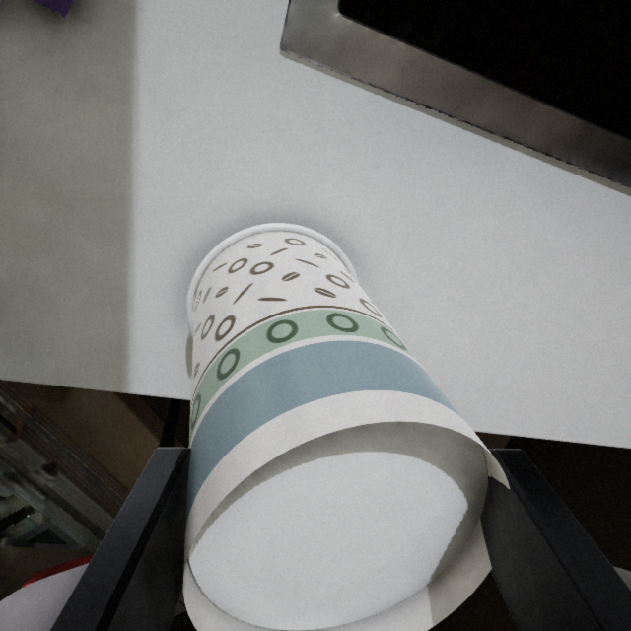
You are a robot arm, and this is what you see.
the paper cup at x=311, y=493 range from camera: 7.0 cm
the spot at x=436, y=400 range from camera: 7.0 cm
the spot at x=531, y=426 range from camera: 25.2 cm
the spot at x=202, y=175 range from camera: 16.2 cm
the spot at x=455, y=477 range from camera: 7.7 cm
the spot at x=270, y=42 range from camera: 15.0 cm
